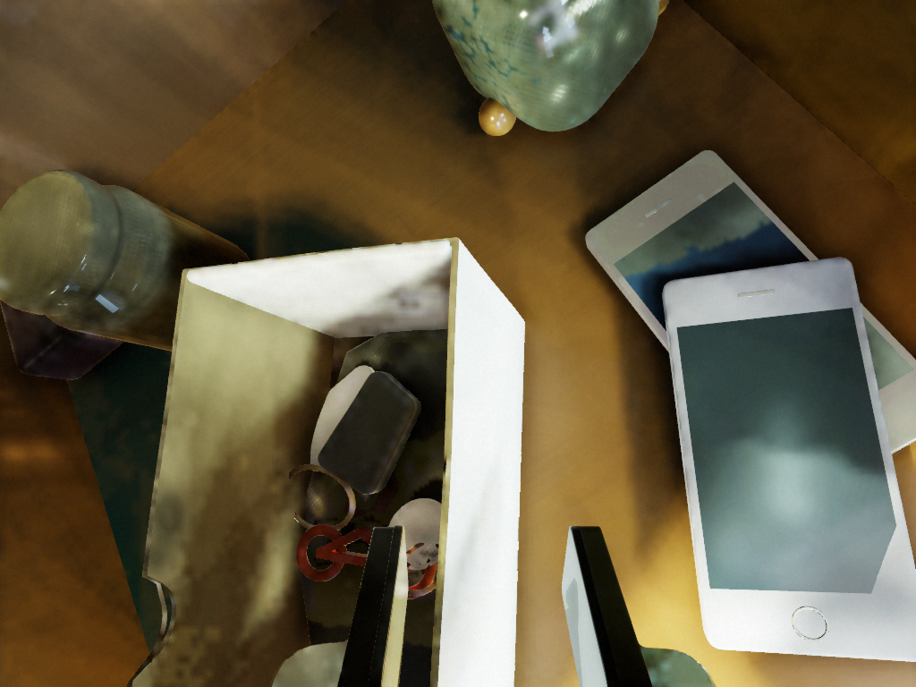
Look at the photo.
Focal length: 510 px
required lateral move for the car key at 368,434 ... Left.
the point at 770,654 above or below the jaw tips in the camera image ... Below.
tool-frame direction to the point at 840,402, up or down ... Up.
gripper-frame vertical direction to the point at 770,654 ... Down.
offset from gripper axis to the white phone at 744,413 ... Right 3.1 inches, up 0.5 inches.
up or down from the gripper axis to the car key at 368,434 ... Down.
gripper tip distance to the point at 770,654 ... 4.0 inches.
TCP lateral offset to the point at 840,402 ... Right 4.0 inches.
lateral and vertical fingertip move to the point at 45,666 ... Left 6.2 inches, down 3.6 inches.
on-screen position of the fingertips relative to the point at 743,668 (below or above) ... Above.
